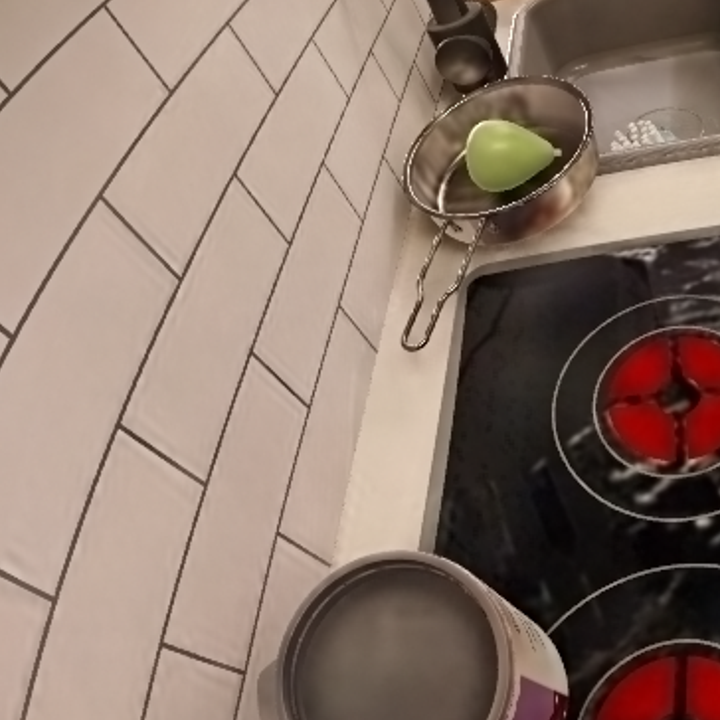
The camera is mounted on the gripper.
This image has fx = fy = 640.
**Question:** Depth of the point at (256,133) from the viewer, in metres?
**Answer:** About 0.229 metres from the camera.

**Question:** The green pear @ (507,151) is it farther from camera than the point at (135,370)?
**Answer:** yes

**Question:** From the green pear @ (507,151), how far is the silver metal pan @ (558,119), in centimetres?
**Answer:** The distance is about 5.7 centimetres.

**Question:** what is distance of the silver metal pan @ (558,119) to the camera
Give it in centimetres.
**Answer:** 30.8 centimetres from the camera.

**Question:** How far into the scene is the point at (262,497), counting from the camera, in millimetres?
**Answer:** The point at (262,497) sits about 210 millimetres away.

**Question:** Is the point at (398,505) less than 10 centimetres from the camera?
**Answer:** no

